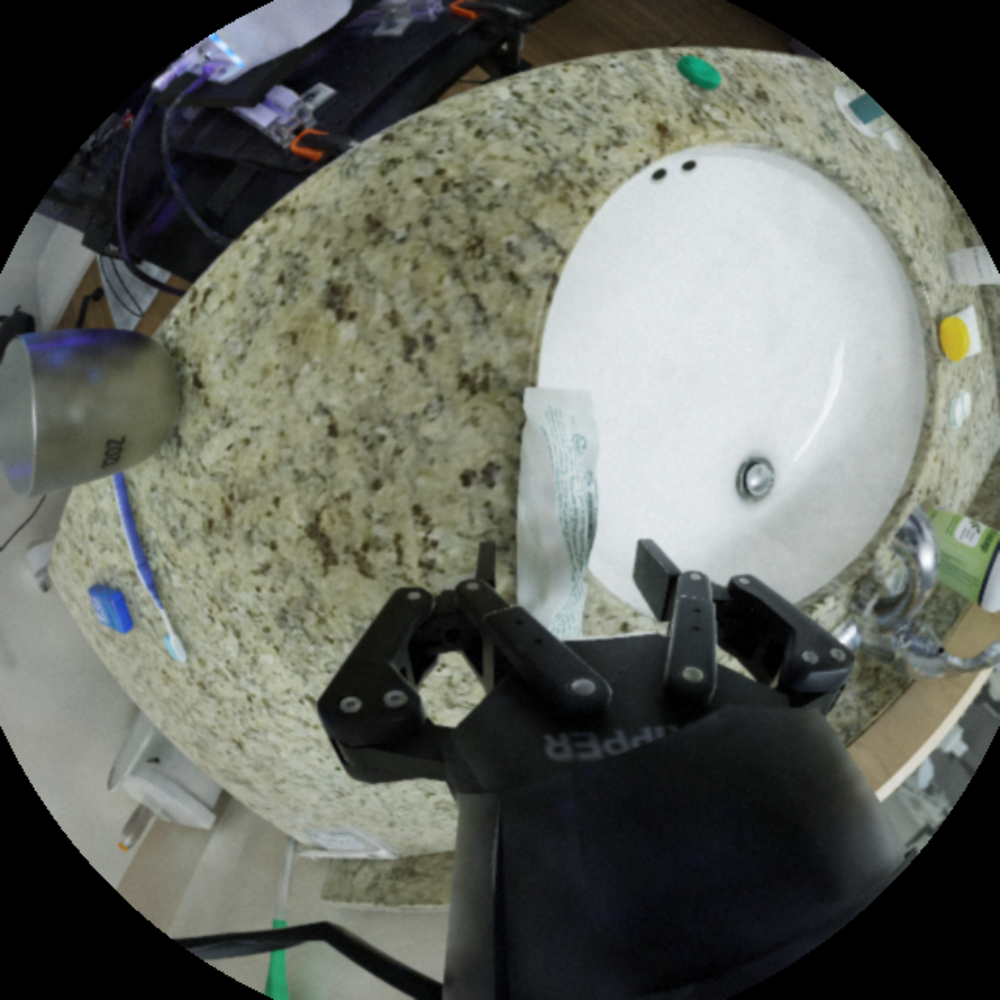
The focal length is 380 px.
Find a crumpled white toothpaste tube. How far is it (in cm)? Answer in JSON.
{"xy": [567, 422], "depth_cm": 15.7}
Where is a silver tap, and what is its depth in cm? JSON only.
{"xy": [897, 660], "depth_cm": 16.2}
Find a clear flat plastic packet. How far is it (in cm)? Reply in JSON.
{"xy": [358, 842], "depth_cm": 30.1}
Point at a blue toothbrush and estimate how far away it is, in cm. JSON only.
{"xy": [142, 567], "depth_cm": 19.1}
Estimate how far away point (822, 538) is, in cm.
28.4
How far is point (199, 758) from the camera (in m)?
0.270
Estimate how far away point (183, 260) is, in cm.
23.4
